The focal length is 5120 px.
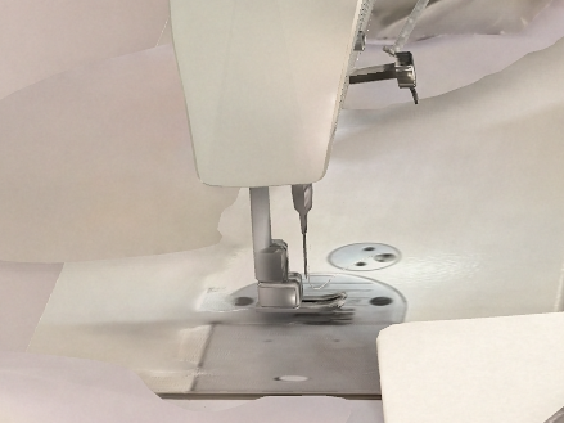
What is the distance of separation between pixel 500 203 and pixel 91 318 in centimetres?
16.3

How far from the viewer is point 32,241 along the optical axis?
5.804ft

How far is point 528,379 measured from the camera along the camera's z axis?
162.8 centimetres

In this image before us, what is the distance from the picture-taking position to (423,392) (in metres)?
1.626

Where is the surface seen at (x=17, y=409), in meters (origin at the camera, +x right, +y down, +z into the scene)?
(-0.080, 0.060, 1.555)

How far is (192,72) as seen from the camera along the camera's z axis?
1639 millimetres

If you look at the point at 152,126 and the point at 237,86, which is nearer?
the point at 237,86

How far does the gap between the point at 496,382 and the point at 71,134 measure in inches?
11.27

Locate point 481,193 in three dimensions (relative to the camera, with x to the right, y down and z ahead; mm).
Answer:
(70, -6, 1793)

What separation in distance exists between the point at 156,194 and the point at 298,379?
0.556ft

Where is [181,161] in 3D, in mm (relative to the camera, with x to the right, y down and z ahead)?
(-36, -18, 1831)

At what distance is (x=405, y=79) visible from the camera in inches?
64.39

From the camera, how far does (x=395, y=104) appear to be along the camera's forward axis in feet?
6.161

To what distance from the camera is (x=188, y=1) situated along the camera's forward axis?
64.09 inches

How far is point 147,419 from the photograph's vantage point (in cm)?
159.5

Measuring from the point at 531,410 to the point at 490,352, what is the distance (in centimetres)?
5.1

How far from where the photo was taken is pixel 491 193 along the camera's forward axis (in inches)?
70.56

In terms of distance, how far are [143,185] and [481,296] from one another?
0.160 meters

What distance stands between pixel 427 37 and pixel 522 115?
79 mm
